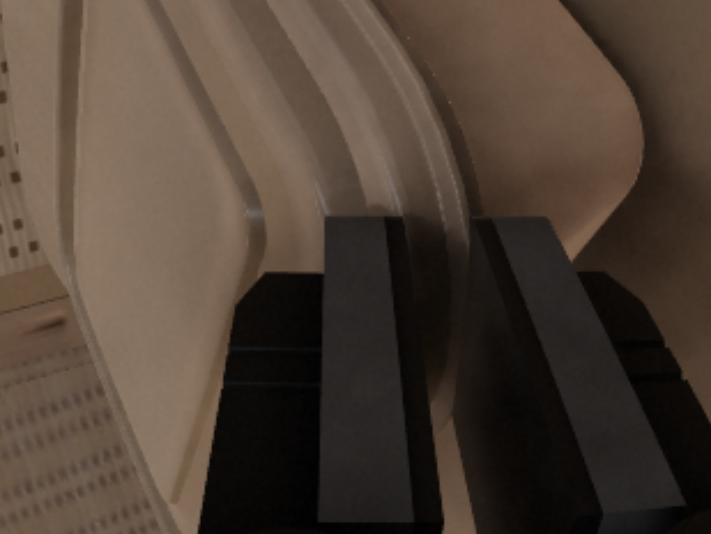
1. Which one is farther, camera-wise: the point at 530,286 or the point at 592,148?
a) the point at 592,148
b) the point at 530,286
a)
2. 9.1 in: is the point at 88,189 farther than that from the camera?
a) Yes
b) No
b)
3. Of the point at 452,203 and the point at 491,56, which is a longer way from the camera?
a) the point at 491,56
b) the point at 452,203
a)
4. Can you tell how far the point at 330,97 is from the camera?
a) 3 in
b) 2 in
a)
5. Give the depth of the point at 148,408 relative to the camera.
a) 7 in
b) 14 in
a)
